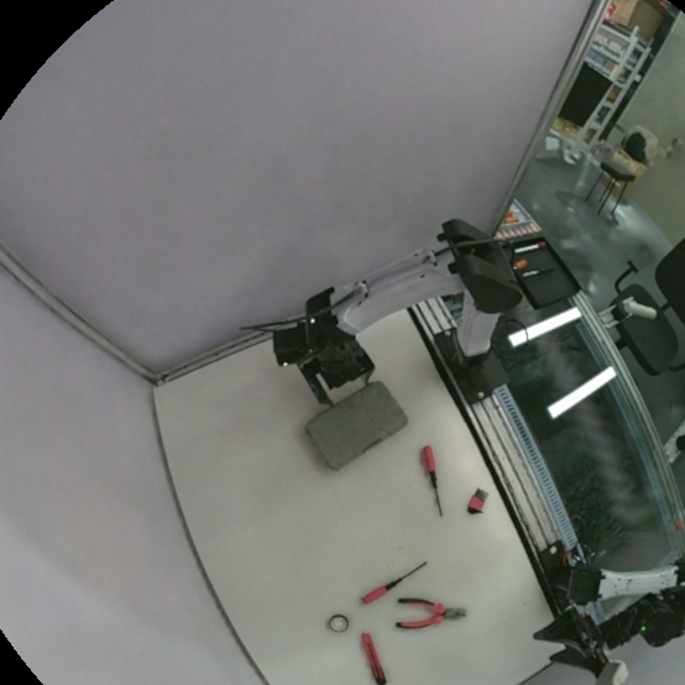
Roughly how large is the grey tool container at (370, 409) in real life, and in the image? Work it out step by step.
Real size: about 19.6 cm
Edge pixels: (316, 449), (395, 400)
Size in pixels = sqrt((395 - 316)^2 + (449 - 400)^2) = 93 px
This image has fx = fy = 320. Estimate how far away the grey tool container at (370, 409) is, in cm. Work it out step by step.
Distance = focal length * real size / size in pixels = 320 * 19.6 / 93 = 67.4 cm
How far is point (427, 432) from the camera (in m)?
0.718
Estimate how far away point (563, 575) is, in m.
0.574
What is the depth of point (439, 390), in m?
0.756
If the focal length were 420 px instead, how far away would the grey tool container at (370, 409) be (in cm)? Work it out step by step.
Distance = focal length * real size / size in pixels = 420 * 19.6 / 93 = 88.5 cm
